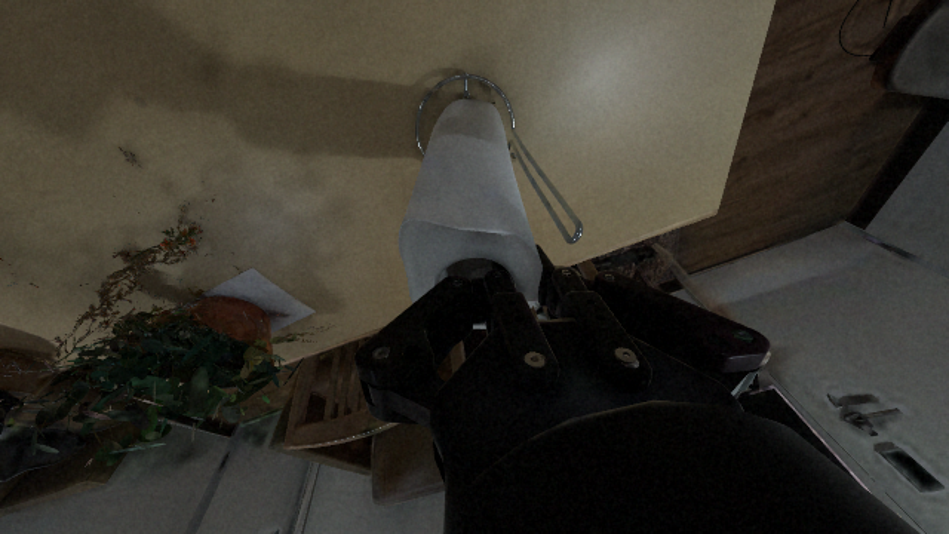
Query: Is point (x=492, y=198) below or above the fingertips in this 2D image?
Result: above
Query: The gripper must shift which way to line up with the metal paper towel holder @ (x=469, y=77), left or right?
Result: left
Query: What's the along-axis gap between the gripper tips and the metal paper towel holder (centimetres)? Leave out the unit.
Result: 22.4
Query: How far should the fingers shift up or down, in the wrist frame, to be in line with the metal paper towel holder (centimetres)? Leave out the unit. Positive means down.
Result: -12.3
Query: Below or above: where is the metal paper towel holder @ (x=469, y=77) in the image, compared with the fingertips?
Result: above
